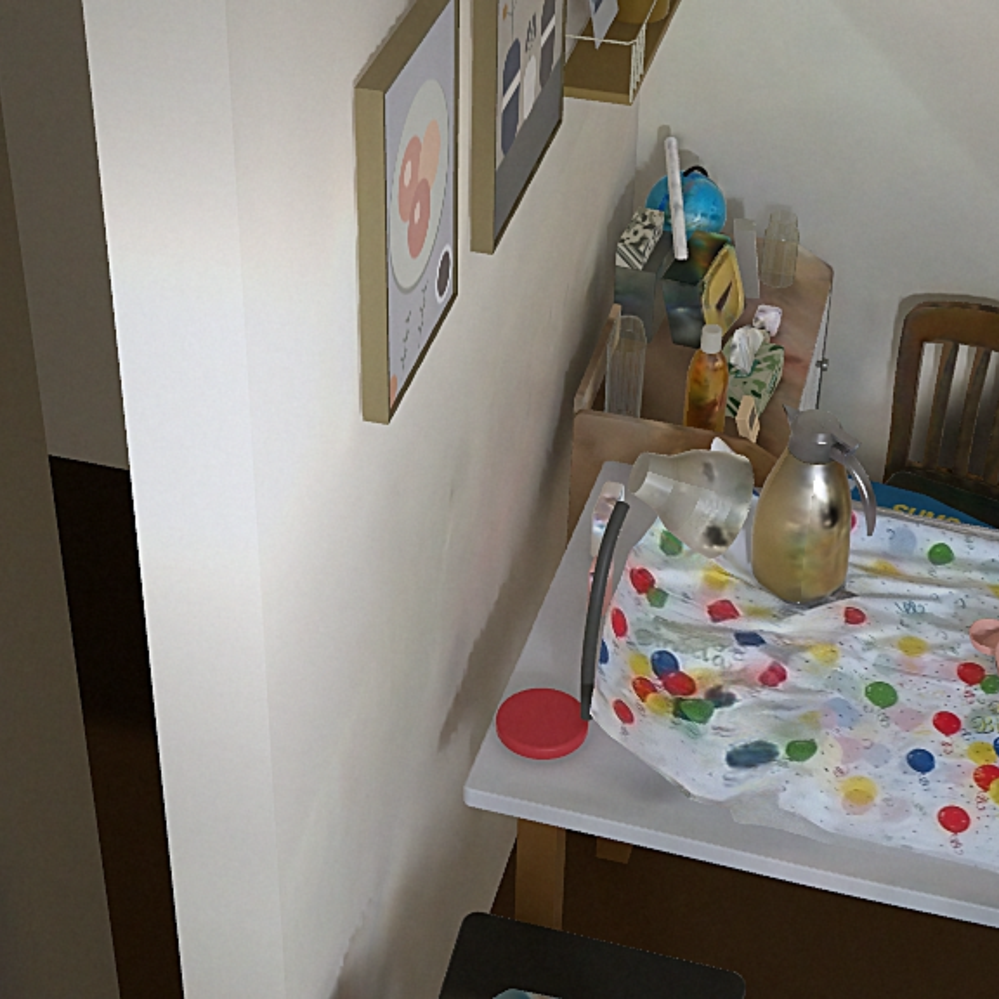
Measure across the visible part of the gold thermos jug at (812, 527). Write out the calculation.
True size: about 17.4 cm
Opposite edges: (752, 521), (871, 534)
Apparent size = sqrt((871 - 752)^2 + (534 - 521)^2) = 120 px
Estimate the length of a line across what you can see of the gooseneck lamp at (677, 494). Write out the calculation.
True size: about 15.5 cm
Opposite edges: (627, 482), (747, 512)
Apparent size = sqrt((747 - 627)^2 + (512 - 482)^2) = 124 px
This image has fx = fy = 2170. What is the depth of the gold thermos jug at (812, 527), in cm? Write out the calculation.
Depth = focal length * true size / apparent size = 2170 * 17.4 / 120 = 314.6 cm
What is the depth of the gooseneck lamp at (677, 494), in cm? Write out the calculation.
Depth = focal length * true size / apparent size = 2170 * 15.5 / 124 = 271.2 cm
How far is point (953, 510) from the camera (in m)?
3.814
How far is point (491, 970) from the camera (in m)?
2.949
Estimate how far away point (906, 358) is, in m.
3.802
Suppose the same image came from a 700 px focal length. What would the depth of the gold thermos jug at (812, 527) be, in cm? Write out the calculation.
Depth = focal length * true size / apparent size = 700 * 17.4 / 120 = 101.5 cm
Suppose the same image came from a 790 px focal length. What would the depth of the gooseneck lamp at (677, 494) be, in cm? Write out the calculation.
Depth = focal length * true size / apparent size = 790 * 15.5 / 124 = 98.8 cm
